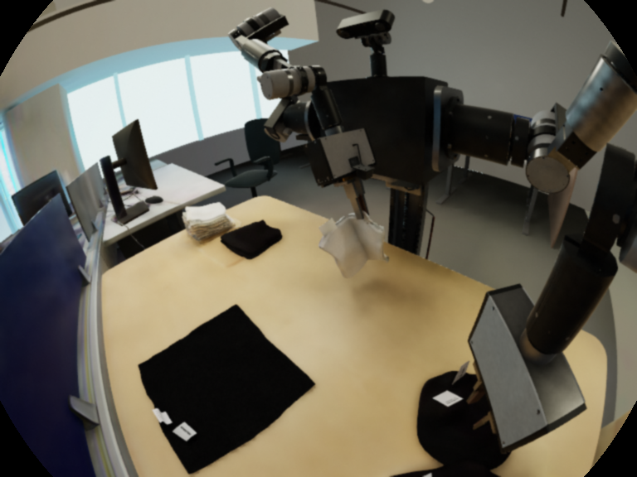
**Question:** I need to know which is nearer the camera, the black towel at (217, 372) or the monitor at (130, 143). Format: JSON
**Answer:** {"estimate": "black towel"}

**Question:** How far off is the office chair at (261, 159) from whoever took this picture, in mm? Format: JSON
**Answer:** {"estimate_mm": 2156}

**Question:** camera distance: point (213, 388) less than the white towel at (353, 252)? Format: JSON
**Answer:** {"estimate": true}

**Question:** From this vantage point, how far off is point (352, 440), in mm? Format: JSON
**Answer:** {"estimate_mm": 306}

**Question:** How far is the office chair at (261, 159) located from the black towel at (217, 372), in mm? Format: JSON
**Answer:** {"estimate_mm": 2027}

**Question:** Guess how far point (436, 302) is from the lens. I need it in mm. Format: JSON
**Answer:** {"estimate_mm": 540}

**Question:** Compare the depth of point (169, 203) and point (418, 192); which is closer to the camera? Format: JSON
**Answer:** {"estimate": "point (418, 192)"}

